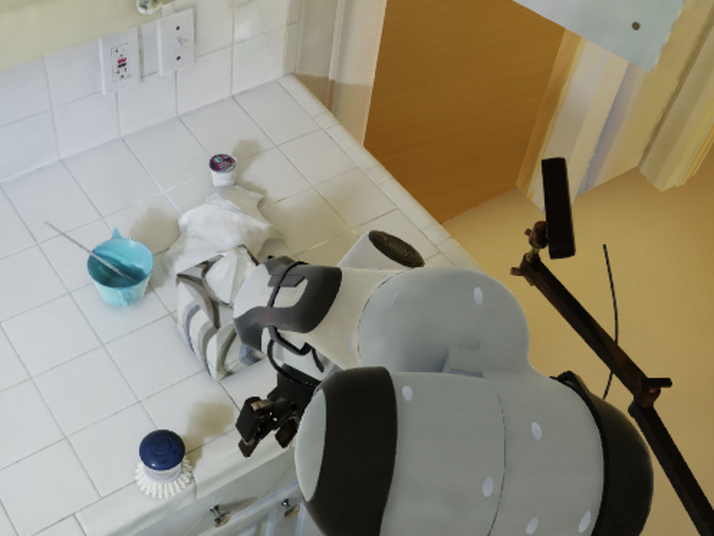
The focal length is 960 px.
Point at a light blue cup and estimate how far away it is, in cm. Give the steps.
Location: (108, 283)
Endpoints: (96, 247), (145, 290)
Size in pixels = √((145 - 96)² + (290 - 247)²) = 65 px
Actual size ≈ 9.9 cm
Distance from the camera = focal length · actual size / size in pixels = 960 · 9.9 / 65 = 146.2 cm
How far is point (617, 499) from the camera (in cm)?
55.5
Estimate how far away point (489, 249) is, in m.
2.801
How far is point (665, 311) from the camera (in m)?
2.695
